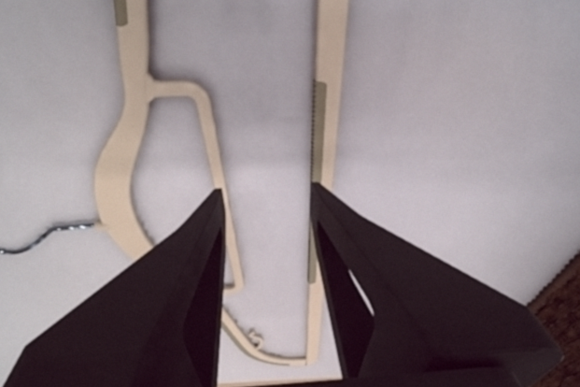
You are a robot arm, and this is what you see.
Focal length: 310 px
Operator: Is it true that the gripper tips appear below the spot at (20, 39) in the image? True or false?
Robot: True
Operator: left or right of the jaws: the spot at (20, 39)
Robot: left
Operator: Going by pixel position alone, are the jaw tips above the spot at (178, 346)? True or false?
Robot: True
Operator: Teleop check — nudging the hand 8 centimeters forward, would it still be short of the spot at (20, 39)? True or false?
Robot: False
